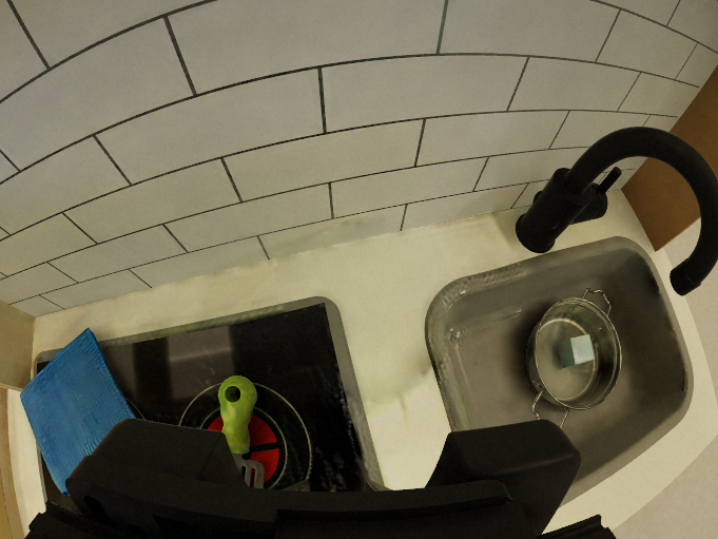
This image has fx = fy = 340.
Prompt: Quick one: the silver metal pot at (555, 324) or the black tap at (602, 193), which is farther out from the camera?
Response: the silver metal pot

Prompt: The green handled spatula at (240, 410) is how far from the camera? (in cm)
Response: 17.7 cm

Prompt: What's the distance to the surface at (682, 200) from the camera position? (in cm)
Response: 20.7 cm

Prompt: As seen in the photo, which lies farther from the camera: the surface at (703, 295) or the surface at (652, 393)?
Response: the surface at (703, 295)

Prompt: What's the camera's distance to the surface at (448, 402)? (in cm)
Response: 20.0 cm

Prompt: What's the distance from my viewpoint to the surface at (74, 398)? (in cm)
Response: 18.1 cm

